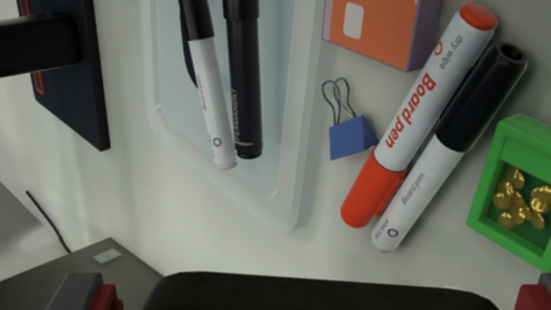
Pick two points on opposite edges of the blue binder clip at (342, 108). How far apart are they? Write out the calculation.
Physical size: about 4.0 cm
Opposite edges: (334, 81), (355, 153)
Size in the image = sqrt((355 - 334)^2 + (153 - 81)^2) = 75 px
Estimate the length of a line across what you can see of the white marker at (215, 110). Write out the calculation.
Physical size: about 8.5 cm
Opposite edges: (201, 39), (227, 169)
Size in the image = sqrt((227 - 201)^2 + (169 - 39)^2) = 133 px
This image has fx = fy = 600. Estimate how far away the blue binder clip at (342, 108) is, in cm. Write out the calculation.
Depth = focal length * physical size / size in the image = 600 * 4.0 / 75 = 32.0 cm
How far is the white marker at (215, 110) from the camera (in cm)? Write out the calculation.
Depth = focal length * physical size / size in the image = 600 * 8.5 / 133 = 38.3 cm
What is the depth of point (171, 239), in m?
0.567
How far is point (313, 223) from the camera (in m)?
0.393
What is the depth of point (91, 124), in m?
0.601
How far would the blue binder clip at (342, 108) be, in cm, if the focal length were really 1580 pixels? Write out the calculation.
Depth = focal length * physical size / size in the image = 1580 * 4.0 / 75 = 84.3 cm
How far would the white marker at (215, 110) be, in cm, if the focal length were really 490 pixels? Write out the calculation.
Depth = focal length * physical size / size in the image = 490 * 8.5 / 133 = 31.3 cm
